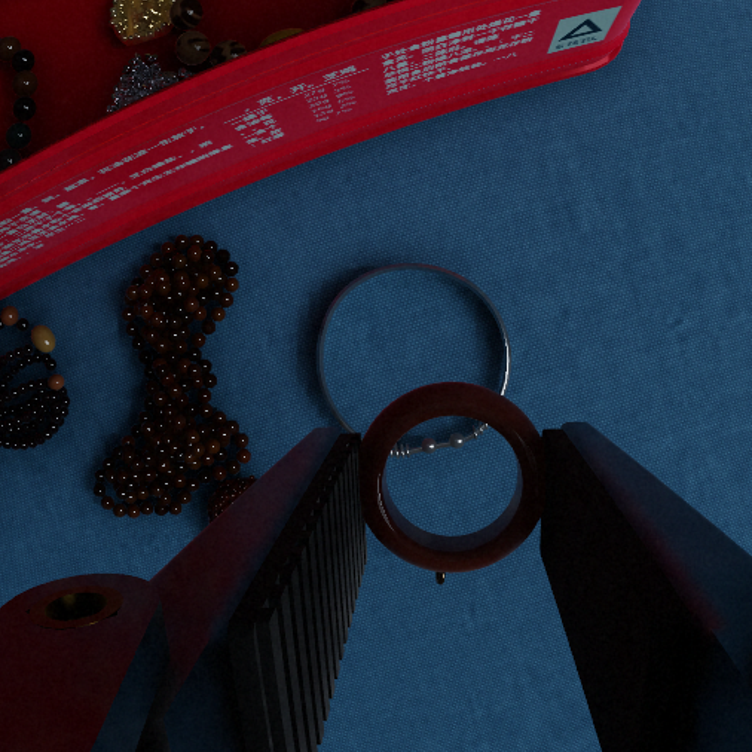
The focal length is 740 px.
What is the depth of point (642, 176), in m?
0.186
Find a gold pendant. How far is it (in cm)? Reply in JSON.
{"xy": [141, 9], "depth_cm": 17.4}
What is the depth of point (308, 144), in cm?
17.5
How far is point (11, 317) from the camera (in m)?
0.188
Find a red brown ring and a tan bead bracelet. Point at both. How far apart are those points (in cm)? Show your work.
Red brown ring: at (402, 409), depth: about 10.3 cm
Tan bead bracelet: at (186, 45), depth: about 17.1 cm
Gap in the image plane: about 12.1 cm
Depth gap = 17.1 - 10.3 = 6.8 cm
Straight-line distance = sqrt(gap in the image plane^2 + depth gap^2) = sqrt(12.1^2 + 6.8^2) = 13.9 cm
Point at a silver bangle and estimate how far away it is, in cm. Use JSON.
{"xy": [318, 357], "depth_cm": 18.9}
